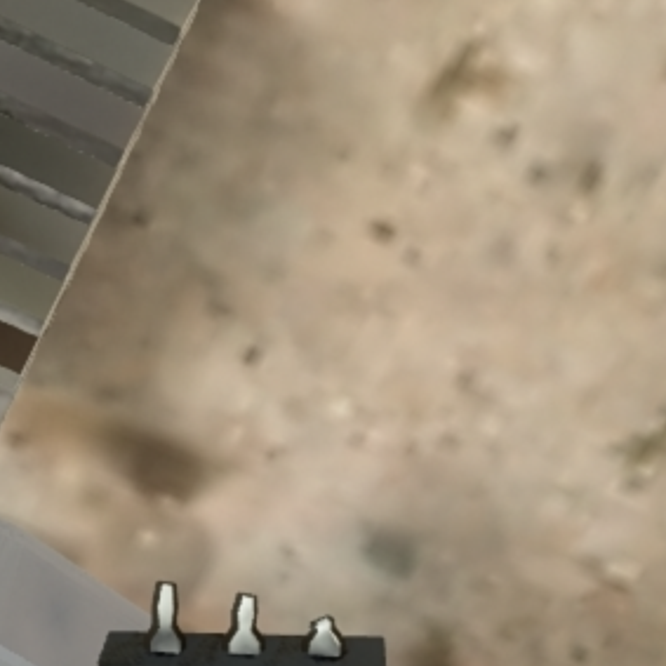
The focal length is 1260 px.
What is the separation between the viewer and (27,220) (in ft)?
0.295

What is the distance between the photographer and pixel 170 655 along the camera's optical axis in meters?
0.087

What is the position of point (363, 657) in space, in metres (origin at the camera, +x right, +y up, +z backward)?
(0.002, -0.022, -0.087)

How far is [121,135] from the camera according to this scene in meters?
0.086

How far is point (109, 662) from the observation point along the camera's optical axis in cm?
8.6

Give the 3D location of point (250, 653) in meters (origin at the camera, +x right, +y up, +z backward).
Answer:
(-0.006, -0.022, -0.087)

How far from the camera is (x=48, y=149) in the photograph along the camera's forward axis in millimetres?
91

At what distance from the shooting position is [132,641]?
8.9cm

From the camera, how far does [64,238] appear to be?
0.090 meters

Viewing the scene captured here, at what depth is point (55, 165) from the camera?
0.291 feet

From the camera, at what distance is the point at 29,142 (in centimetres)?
9.1
